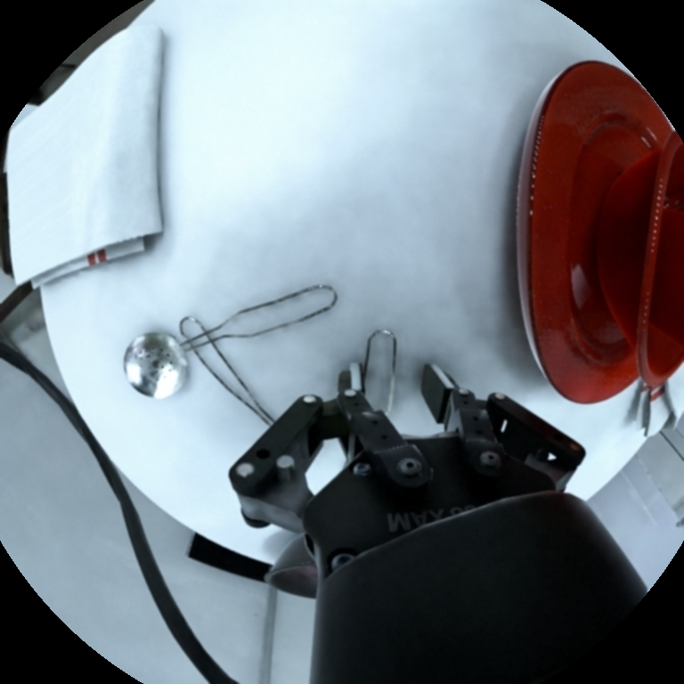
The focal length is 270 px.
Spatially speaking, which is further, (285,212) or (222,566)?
(222,566)

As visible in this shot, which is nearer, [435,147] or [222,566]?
[435,147]

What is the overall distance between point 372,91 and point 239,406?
0.695ft

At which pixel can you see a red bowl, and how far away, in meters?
[633, 248], 0.070 meters

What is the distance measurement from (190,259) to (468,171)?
161mm

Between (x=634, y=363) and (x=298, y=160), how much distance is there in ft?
0.998

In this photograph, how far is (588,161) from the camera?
88 millimetres

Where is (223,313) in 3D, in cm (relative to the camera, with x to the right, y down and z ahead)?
(-7.0, -1.7, 14.9)

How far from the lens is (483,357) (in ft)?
0.544

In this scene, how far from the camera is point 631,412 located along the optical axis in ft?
0.704

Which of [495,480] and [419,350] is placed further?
[419,350]

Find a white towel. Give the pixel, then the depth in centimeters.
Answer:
(93, 209), 8.3 centimeters

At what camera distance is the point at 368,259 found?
0.450 ft

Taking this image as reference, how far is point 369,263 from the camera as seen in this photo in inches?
5.44

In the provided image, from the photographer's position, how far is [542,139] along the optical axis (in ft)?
0.248

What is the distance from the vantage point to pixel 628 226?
7.2cm

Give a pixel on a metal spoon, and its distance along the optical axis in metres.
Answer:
(135, 348), 0.141 metres

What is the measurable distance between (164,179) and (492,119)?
186 millimetres

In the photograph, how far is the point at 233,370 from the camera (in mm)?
166

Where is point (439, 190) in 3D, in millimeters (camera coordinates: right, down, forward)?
(50, -78, 120)
